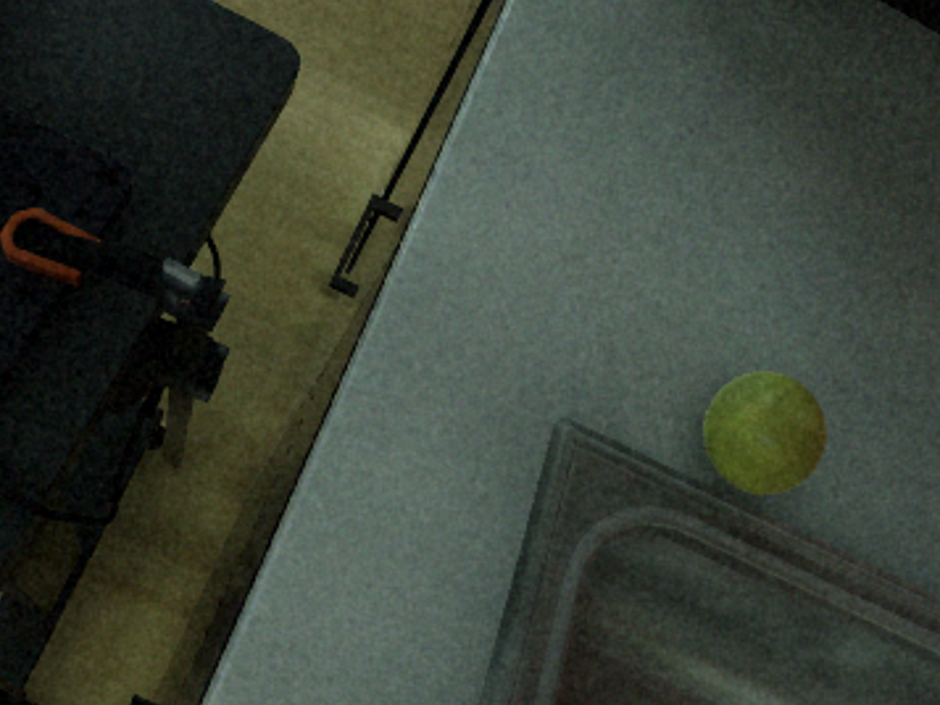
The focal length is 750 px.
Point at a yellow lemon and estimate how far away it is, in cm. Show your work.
Position in the image: (772, 427)
Edge pixels: (721, 475), (807, 389)
Size in pixels = √((807 - 721)² + (475 - 389)²) = 122 px
Real size ≈ 6.1 cm
Depth = focal length · real size / size in pixels = 750 · 6.1 / 122 = 37.5 cm
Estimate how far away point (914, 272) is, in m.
0.534
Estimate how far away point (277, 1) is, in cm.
162.7
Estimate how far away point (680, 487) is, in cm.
40.4
